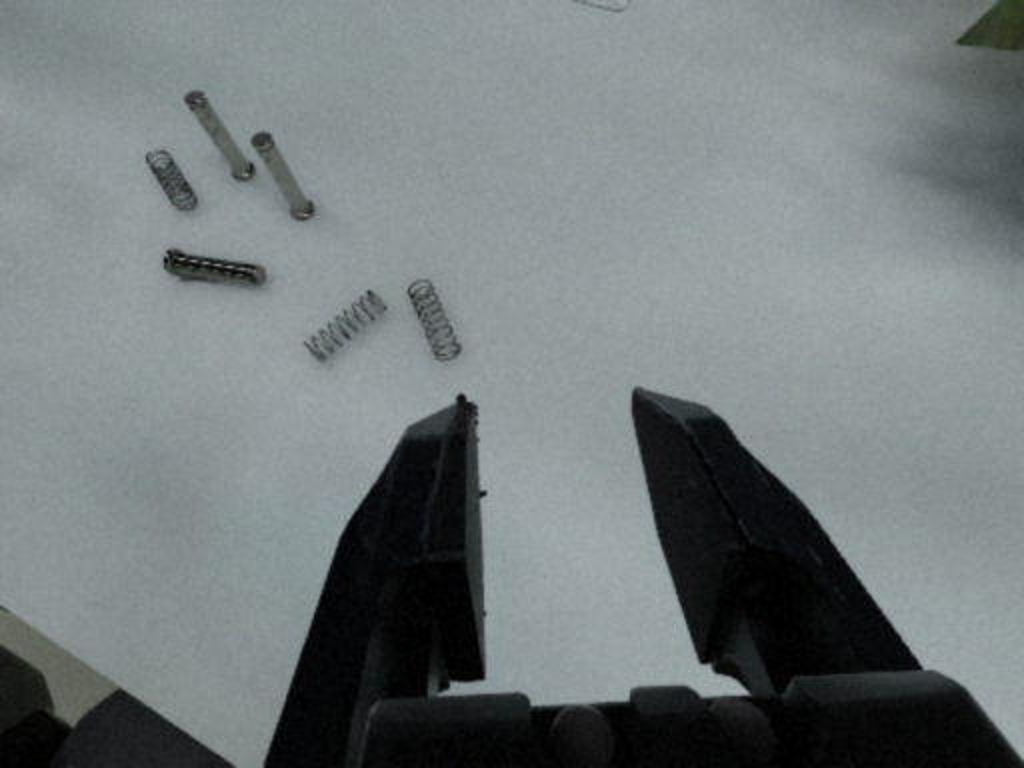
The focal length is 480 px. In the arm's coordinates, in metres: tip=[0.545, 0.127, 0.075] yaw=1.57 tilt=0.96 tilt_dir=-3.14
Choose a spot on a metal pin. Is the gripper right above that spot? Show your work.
Metal pin: at (275, 165)
Where the gripper would land: (536, 508)
Offset right in the picture ≈ -0.144 m
Offset up in the picture ≈ 0.202 m
Picture right, in the arm's axes = (cos(yaw), sin(yaw)) = (cos(1.57), sin(1.57)) = (0.001, 1.000)
Picture up, in the arm's axes = (-sin(yaw), cos(yaw)) = (-1.000, 0.001)
Move = offset right * picture right + offset up * picture up = -0.144 * (0.001, 1.000) + 0.202 * (-1.000, 0.001) = (-0.202, -0.144) m
New position = tip + move = (0.545, 0.127) + (-0.202, -0.144) = (0.343, -0.017) m
Length of the move = sqrt((-0.202)^2 + (-0.144)^2) = 0.248 m
Lined up (within 0.02 m)? 0.248 >= 0.02, so no
